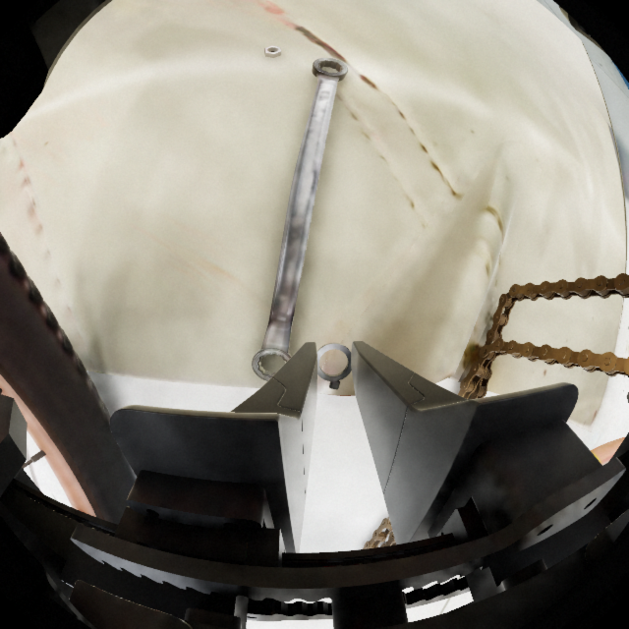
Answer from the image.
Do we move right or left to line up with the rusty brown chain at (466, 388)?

Right.

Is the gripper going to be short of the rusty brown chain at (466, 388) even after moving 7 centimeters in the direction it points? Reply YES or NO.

NO.

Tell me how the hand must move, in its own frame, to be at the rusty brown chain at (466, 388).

91 millimeters to the right; 48 millimeters down; 31 millimeters forward.

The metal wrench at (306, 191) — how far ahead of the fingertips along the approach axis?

~53 millimeters.

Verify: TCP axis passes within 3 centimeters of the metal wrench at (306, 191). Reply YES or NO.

NO.

